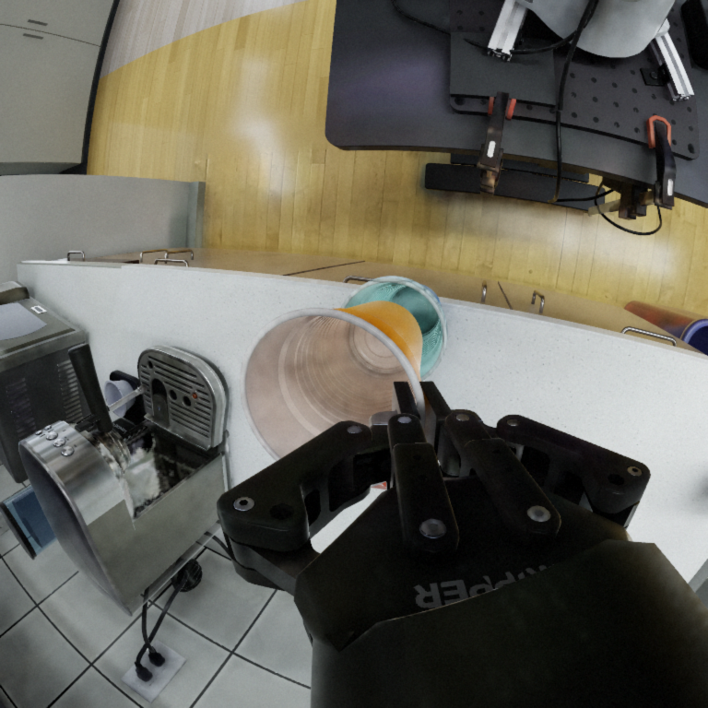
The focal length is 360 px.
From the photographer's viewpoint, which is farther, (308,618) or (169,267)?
(169,267)

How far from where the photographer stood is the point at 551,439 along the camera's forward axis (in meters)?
0.106

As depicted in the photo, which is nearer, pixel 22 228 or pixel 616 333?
pixel 616 333

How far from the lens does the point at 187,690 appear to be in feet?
1.261

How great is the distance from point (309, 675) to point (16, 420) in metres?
0.741

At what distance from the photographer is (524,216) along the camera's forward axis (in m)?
1.050

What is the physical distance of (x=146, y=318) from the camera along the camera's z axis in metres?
0.566

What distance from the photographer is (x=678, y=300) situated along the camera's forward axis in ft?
3.003

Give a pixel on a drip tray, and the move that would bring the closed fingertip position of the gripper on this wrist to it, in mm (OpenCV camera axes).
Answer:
(182, 371), offset (-287, 5, 337)

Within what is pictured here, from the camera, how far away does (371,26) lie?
1.050ft

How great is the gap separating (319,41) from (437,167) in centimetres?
76.3

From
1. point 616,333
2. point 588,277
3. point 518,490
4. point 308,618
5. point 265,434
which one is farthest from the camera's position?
point 588,277

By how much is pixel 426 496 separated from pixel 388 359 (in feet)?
0.642

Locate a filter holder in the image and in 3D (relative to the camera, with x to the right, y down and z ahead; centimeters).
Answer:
(118,444), at (-30.2, 11.6, 38.7)

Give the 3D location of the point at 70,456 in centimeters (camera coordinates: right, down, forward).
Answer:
(-32.3, 11.7, 31.4)

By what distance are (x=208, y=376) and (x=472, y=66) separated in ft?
1.710

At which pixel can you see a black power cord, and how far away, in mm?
(188, 580), 549 mm

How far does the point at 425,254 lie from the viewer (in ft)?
3.947

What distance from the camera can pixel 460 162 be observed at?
0.971 m

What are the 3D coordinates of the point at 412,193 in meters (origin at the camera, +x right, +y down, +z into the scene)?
(0.201, -0.553, 1.152)
